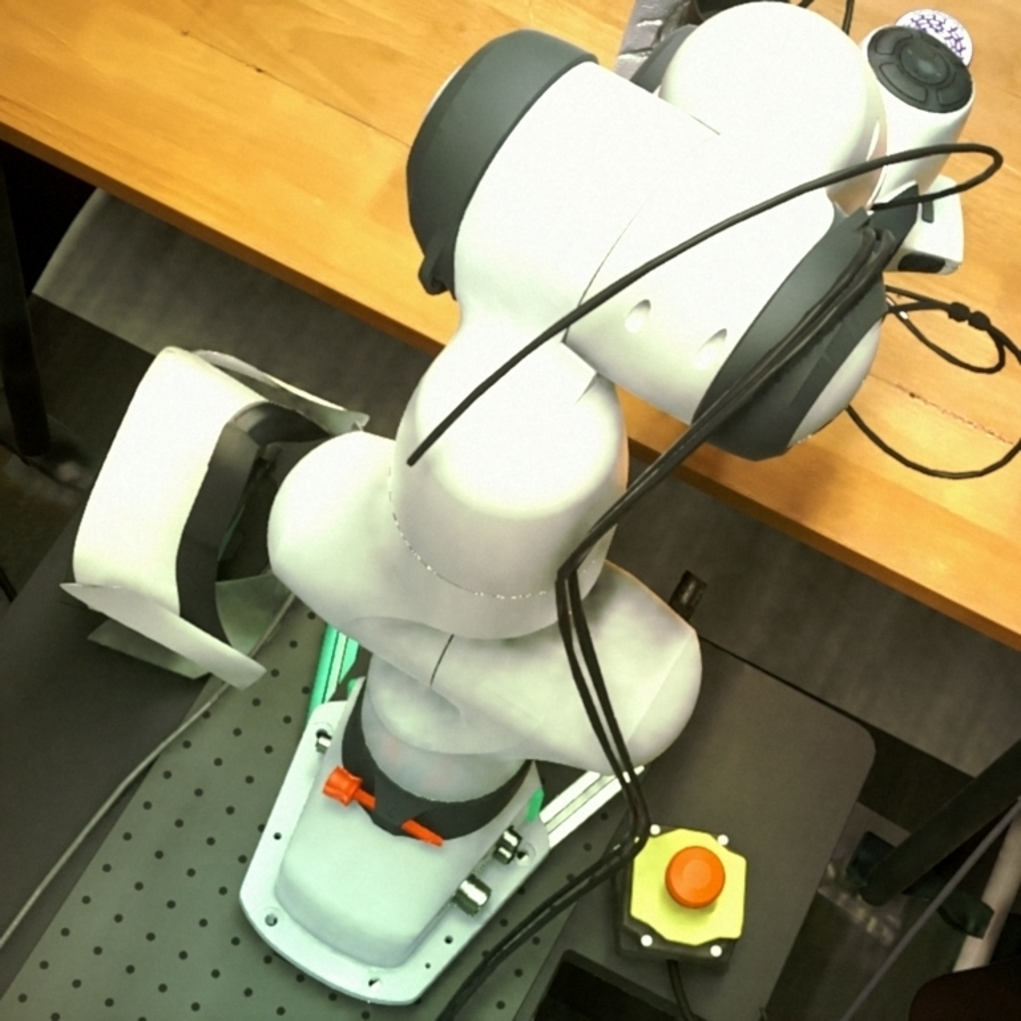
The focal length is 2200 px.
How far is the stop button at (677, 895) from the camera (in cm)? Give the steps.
Physical size ≈ 9.5 cm
Edges: (610, 888), (744, 902)
Apparent size = sqrt((744 - 610)^2 + (902 - 888)^2) = 135 px
Depth = focal length * physical size / apparent size = 2200 * 9.5 / 135 = 154.8 cm
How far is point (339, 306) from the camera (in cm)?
171.1
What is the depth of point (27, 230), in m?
2.489
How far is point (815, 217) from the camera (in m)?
0.910
